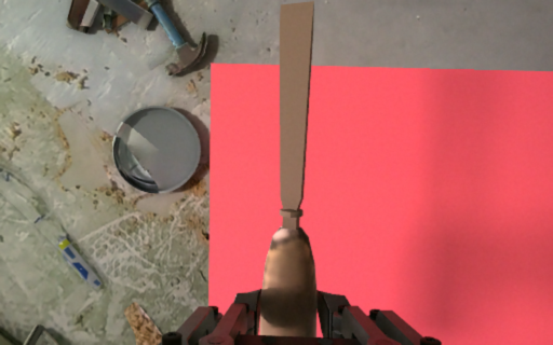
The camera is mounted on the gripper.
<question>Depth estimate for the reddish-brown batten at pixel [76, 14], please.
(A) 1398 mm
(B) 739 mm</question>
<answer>(B)</answer>
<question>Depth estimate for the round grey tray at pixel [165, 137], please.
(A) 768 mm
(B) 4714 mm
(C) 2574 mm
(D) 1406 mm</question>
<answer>(A)</answer>
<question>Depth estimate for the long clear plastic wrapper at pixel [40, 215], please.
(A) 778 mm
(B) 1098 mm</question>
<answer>(A)</answer>
